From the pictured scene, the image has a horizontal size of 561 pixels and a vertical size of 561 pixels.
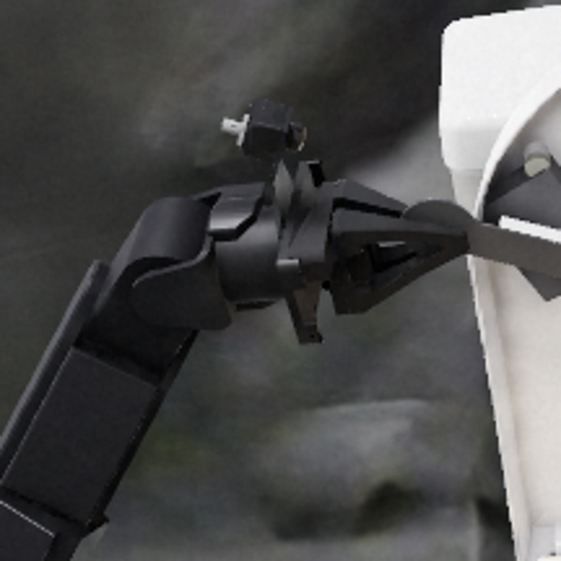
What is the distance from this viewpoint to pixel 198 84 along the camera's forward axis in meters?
1.16

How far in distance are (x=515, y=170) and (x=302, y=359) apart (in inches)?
22.78

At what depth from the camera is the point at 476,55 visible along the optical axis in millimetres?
901

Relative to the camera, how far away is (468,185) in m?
0.89

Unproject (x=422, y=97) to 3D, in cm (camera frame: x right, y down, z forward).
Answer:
(12.5, -16.1, 120.4)

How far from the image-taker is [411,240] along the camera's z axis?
800 mm

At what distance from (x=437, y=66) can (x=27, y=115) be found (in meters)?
0.36

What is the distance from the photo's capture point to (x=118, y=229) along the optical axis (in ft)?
4.28

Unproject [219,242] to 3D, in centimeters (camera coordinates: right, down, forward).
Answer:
(-3.6, -2.3, 81.8)

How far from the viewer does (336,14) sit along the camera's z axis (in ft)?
3.63

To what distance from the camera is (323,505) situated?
1442 millimetres

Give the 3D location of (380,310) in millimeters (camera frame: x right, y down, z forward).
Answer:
(93, 27, 1281)

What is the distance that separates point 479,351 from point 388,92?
0.822 ft

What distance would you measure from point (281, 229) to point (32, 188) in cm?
52.3

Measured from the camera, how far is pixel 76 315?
2.833ft

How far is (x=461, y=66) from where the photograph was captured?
897mm
